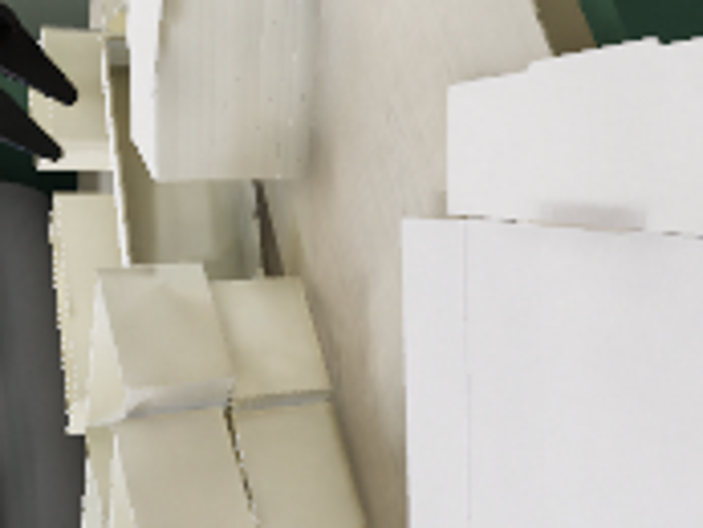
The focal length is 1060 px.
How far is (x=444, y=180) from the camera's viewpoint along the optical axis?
1.450 ft

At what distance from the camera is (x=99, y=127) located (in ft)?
2.667

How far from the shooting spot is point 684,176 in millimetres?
267

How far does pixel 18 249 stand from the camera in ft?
5.261

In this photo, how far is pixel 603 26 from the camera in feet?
1.346

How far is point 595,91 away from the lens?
0.313 m

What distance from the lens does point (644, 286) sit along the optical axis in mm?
299

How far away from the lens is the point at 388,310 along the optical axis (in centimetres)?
51.3
